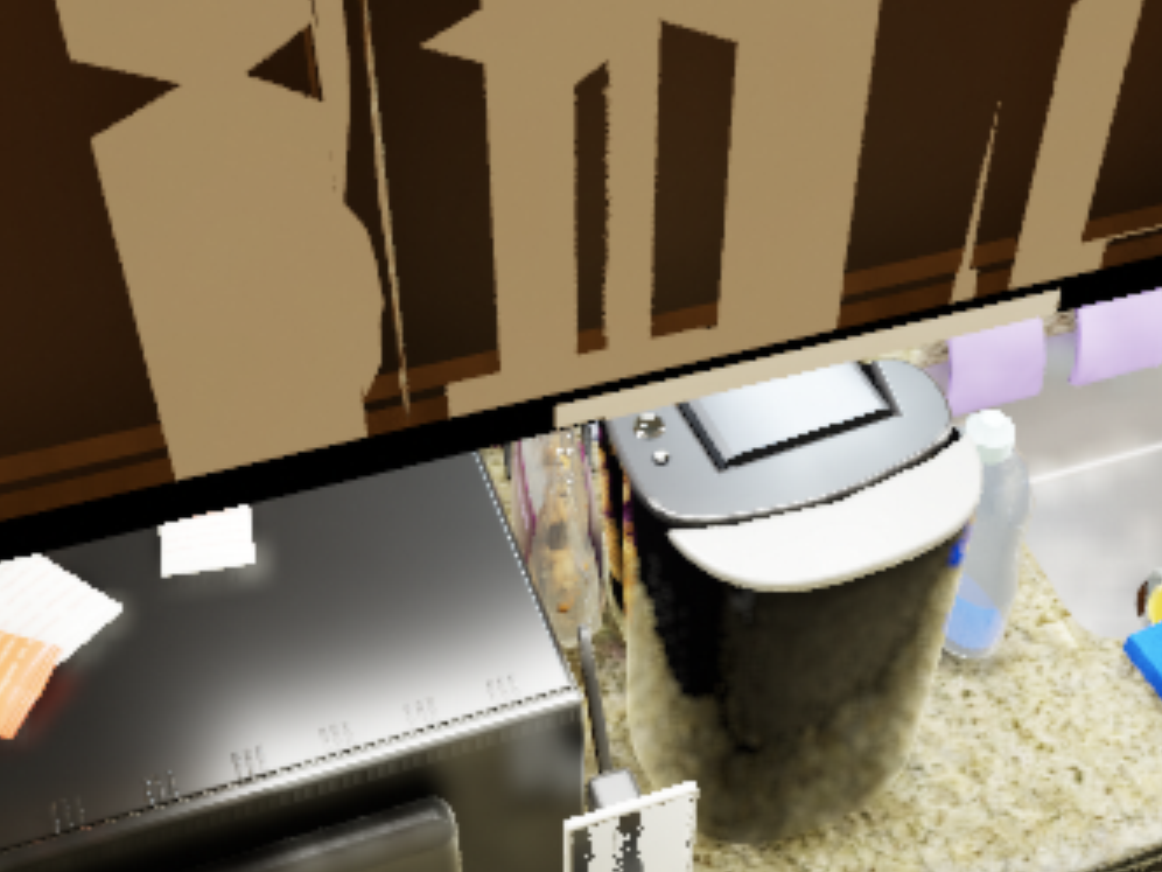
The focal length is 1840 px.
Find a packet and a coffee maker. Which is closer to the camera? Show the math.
Packet: pixel (40, 604), depth ≈ 99.9 cm
Coffee maker: pixel (719, 653), depth ≈ 111.0 cm
Depths: 99.9 < 111.0
Answer: packet
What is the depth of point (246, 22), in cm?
54.6
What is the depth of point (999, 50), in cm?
69.7
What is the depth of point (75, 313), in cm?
61.0
